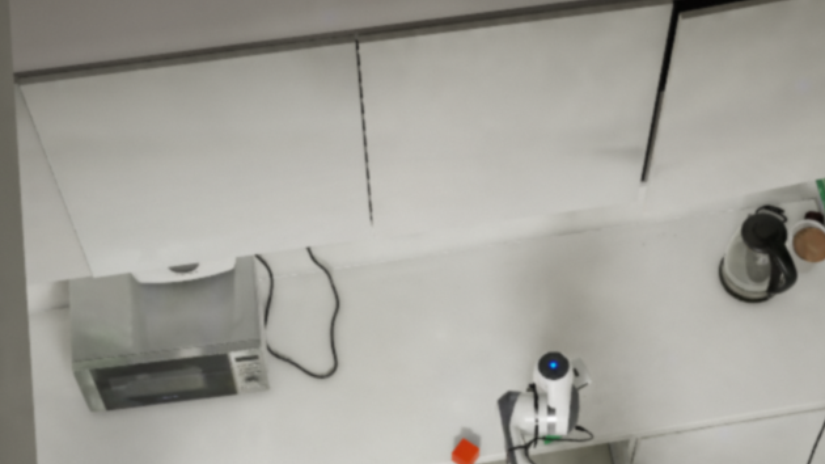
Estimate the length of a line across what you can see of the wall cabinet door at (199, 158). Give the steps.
Actual span ~ 59.6 cm
Edge pixels: (55, 177), (363, 138)
Span in the image = sqrt((363 - 55)**2 + (177 - 138)**2) = 310 px
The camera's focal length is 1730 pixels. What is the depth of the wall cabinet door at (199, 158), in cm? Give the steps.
Distance from the camera = focal length * actual span / span in the image = 1730 * 59.6 / 310 = 332.6 cm
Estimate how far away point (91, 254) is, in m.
3.606
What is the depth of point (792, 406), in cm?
432.8
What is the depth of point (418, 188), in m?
3.616
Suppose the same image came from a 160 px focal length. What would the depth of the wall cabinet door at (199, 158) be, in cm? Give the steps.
Distance from the camera = focal length * actual span / span in the image = 160 * 59.6 / 310 = 30.8 cm
